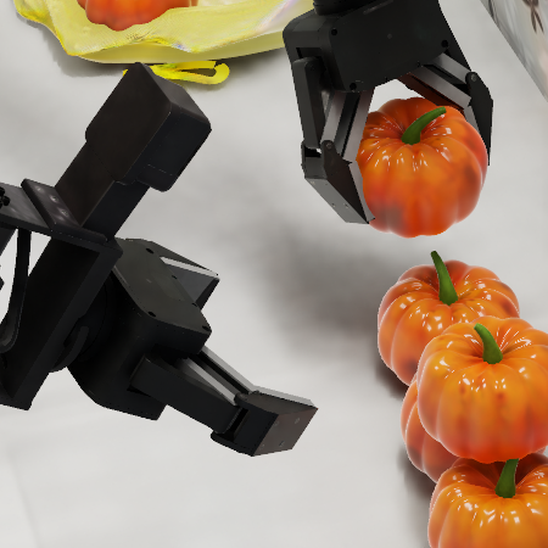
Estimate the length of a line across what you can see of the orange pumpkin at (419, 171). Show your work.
Physical size ~ 8.0 cm
Endpoints: (402, 237), (437, 106)
Size in pixels = sqrt((437 - 402)**2 + (237 - 106)**2) = 136 px
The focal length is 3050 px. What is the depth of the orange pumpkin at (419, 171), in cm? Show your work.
Depth = focal length * physical size / size in pixels = 3050 * 8.0 / 136 = 179.4 cm
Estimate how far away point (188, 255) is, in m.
1.971
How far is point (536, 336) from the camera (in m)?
1.695
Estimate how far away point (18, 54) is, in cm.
217.0
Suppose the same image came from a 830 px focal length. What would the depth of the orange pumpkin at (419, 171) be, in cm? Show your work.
Depth = focal length * physical size / size in pixels = 830 * 8.0 / 136 = 48.8 cm
